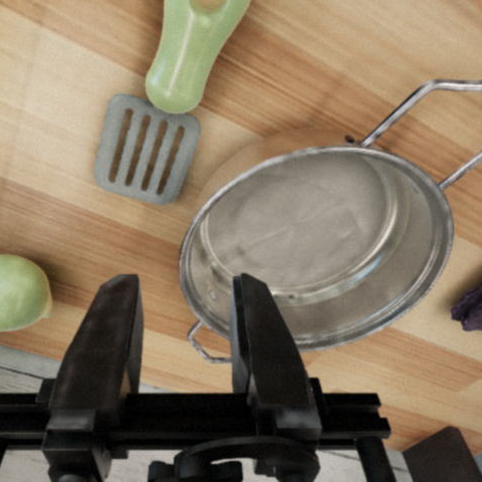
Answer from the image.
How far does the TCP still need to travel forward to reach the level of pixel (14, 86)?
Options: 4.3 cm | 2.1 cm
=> 4.3 cm
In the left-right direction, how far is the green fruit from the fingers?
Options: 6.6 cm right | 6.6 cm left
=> 6.6 cm left
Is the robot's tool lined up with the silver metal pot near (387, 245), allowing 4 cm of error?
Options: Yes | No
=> No
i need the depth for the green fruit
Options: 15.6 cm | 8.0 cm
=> 15.6 cm
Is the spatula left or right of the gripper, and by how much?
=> 0.3 cm right
